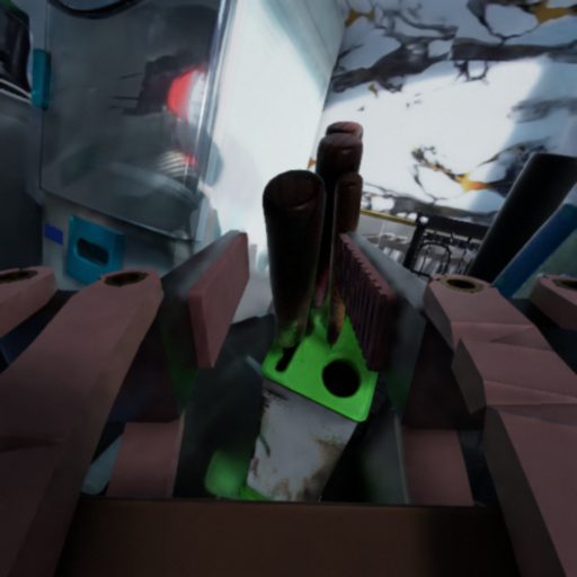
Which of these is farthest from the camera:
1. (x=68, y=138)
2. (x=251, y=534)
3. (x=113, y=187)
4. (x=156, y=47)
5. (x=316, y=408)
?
(x=68, y=138)

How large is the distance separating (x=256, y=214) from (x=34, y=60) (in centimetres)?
43.0

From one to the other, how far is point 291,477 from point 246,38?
0.504m

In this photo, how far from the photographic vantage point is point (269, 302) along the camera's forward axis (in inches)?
27.52

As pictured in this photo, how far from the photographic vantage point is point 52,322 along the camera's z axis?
0.101 feet

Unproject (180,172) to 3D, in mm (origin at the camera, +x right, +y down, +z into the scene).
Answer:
(-141, -151, 352)

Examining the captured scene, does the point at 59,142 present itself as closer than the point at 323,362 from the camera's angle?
No

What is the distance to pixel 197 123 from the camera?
339mm

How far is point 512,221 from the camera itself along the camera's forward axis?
0.146m

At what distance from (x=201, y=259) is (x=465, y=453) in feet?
0.528

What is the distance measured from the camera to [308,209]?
8.8 cm

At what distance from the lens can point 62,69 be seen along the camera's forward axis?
0.426 meters

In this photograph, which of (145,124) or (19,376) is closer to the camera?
(19,376)

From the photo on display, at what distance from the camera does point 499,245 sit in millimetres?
152

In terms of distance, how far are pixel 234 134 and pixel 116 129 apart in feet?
0.547

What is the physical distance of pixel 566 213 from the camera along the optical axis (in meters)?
0.110

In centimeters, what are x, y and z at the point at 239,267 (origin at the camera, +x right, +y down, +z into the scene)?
(-1.6, -0.7, 9.0)
